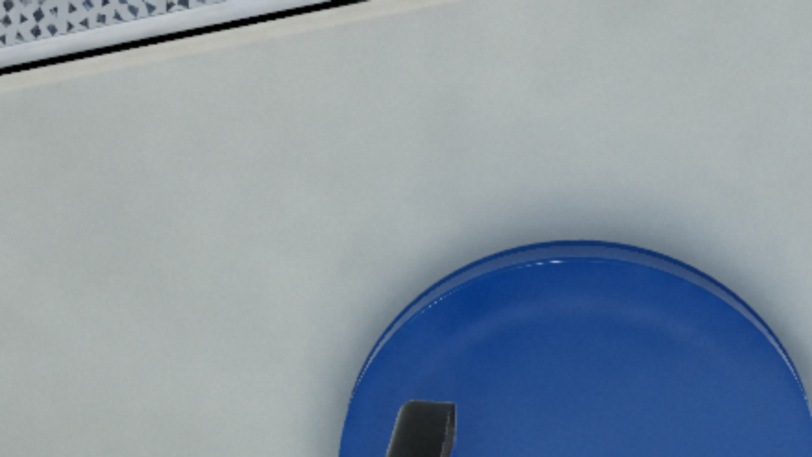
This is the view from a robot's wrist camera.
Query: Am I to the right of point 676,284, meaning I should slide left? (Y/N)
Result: Y
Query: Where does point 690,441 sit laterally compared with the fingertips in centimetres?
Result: Left 0.9 centimetres
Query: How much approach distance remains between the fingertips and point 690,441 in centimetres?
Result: About 1.6 centimetres
